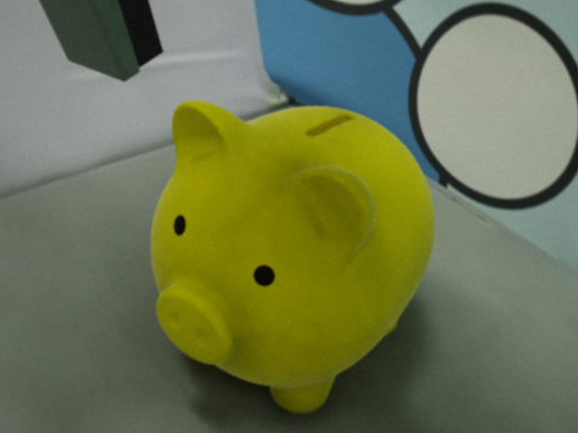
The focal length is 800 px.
camera range to the yellow piggy bank at (327, 243) (cm): 23.6
Euclidean distance the yellow piggy bank at (327, 243) to the point at (231, 367) (cm): 5.9
the point at (567, 421) observed depth (cm): 29.7
the point at (210, 161) depth (cm): 25.1
